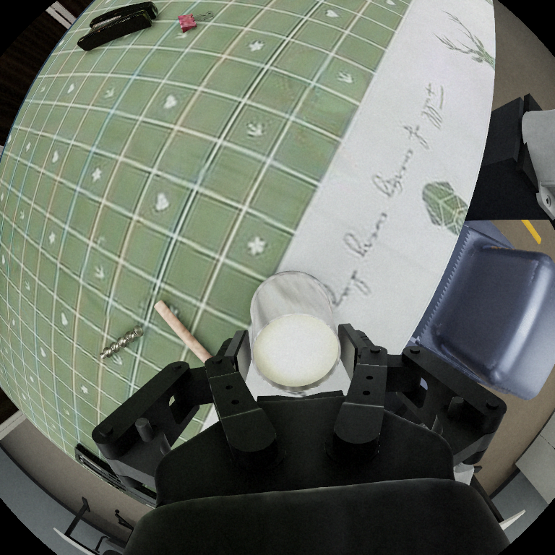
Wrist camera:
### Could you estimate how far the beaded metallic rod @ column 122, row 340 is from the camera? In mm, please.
219 mm

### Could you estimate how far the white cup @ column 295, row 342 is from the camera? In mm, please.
137 mm

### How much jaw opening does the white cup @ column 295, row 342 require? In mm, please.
49 mm

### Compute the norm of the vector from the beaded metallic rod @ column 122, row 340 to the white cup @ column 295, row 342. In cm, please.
19.7 cm

